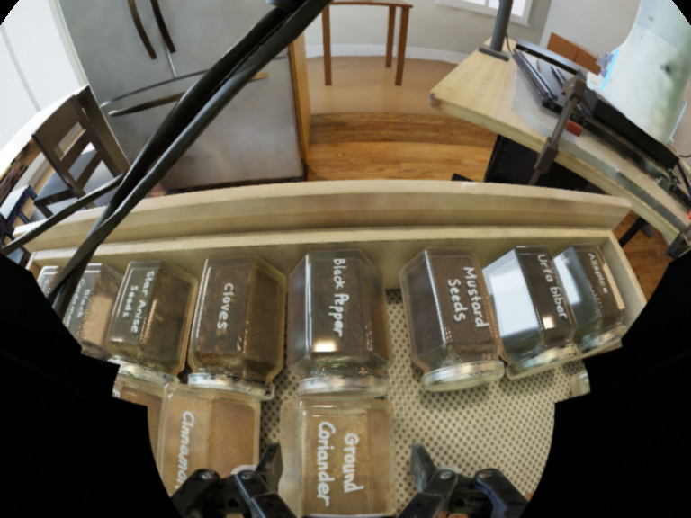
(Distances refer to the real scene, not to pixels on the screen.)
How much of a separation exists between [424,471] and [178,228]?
9.21 inches

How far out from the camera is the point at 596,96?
0.244 meters

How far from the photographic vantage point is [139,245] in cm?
20.2

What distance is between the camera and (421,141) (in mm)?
1674

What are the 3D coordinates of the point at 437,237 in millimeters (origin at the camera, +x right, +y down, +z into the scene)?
(68, -16, 204)

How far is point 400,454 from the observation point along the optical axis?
0.601 ft

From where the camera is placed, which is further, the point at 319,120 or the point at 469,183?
the point at 319,120

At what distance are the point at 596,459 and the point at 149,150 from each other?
0.097m

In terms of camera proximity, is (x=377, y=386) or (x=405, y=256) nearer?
(x=377, y=386)

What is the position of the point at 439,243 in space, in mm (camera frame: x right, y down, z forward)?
(71, -12, 208)

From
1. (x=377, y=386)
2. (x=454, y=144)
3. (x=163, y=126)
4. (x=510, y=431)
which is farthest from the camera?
(x=454, y=144)

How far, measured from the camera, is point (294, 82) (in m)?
1.127

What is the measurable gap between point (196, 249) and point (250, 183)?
134.7 cm

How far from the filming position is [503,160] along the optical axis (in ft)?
2.574

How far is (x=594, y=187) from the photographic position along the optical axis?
0.751 meters

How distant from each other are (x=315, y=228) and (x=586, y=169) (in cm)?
34.8

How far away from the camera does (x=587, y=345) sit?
6.97 inches

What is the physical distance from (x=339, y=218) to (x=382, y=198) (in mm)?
35

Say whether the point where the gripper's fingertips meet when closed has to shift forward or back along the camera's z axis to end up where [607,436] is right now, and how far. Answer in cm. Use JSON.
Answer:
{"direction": "back", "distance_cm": 14.3}

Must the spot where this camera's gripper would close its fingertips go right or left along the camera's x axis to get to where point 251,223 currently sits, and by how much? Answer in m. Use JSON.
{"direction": "left", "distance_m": 0.070}

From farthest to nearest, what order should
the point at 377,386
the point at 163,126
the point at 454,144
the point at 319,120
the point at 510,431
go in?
the point at 319,120
the point at 454,144
the point at 510,431
the point at 377,386
the point at 163,126

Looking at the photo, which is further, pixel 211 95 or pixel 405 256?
pixel 405 256

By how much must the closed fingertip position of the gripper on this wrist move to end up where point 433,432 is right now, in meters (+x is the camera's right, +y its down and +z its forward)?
(0.069, 0.017, 0.040)

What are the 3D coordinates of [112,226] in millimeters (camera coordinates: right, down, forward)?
(-71, -10, 67)

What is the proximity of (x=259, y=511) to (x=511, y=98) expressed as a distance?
0.530 m

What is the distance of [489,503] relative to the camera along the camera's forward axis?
86mm

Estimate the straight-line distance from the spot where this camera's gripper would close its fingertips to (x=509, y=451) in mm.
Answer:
145
